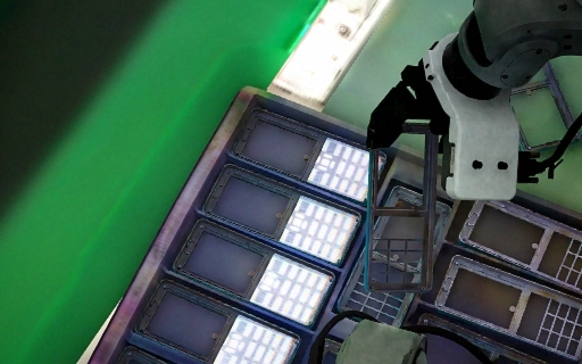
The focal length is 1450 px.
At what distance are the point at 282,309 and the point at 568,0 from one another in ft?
1.325

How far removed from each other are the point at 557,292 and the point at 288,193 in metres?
0.246

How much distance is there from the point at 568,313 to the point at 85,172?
438 millimetres

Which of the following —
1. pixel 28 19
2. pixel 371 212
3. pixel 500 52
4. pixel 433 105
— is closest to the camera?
pixel 500 52

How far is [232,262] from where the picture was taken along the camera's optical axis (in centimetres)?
123.7

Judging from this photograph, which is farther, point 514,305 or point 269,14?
point 269,14

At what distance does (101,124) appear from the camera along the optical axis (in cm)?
131.2

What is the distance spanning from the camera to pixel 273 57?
134.9 cm

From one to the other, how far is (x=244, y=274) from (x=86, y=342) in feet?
0.473

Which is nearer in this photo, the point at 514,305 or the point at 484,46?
the point at 484,46

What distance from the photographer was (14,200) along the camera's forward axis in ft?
4.176

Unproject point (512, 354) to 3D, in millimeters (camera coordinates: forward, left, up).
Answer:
(1197, -183, -142)

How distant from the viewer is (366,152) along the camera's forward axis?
50.65 inches

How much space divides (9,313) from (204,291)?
0.541ft

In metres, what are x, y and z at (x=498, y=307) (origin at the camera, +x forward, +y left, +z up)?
(1.220, -0.175, -0.106)

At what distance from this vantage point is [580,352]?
119.9 cm

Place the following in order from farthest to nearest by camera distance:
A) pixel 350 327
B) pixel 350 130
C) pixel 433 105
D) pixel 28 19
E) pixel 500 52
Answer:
pixel 28 19
pixel 350 130
pixel 350 327
pixel 433 105
pixel 500 52

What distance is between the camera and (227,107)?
1322 millimetres

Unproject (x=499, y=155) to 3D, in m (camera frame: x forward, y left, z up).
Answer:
(0.992, -0.143, 0.018)

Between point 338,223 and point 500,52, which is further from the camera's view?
point 338,223

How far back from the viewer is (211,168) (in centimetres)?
126.3

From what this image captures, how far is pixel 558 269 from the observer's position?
4.061ft

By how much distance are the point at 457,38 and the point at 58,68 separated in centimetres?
48.2
